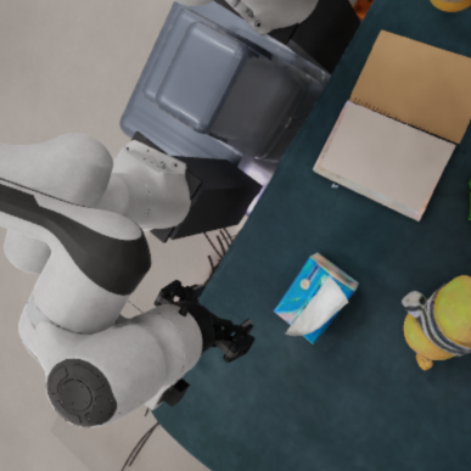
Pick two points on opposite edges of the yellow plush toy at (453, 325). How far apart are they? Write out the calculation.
Physical size ≈ 11.5 cm
Opposite edges: (439, 287), (465, 354)
Size in the image = √((465 − 439)² + (354 − 287)²) = 72 px
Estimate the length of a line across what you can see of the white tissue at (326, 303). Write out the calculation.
Physical size ≈ 10.9 cm
Opposite edges: (302, 335), (339, 287)
Size in the image = √((339 − 302)² + (335 − 287)²) = 61 px
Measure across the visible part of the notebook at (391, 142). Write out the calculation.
Physical size ≈ 29.1 cm
Opposite edges: (366, 196), (438, 48)
Size in the image = √((438 − 366)² + (196 − 48)²) = 165 px
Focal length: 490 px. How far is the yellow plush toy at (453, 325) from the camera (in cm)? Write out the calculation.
Depth = focal length × physical size / size in the image = 490 × 11.5 / 72 = 78.3 cm
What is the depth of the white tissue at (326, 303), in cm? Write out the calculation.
Depth = focal length × physical size / size in the image = 490 × 10.9 / 61 = 87.6 cm
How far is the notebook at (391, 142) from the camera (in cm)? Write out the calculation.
Depth = focal length × physical size / size in the image = 490 × 29.1 / 165 = 86.4 cm
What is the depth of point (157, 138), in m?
1.559
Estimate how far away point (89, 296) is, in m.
0.495
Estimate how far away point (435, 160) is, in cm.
88.1
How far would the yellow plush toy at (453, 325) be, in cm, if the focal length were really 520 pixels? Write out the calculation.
Depth = focal length × physical size / size in the image = 520 × 11.5 / 72 = 83.1 cm
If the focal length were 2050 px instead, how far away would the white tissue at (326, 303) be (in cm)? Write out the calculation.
Depth = focal length × physical size / size in the image = 2050 × 10.9 / 61 = 366.3 cm
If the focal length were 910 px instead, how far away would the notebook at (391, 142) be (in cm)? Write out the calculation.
Depth = focal length × physical size / size in the image = 910 × 29.1 / 165 = 160.5 cm
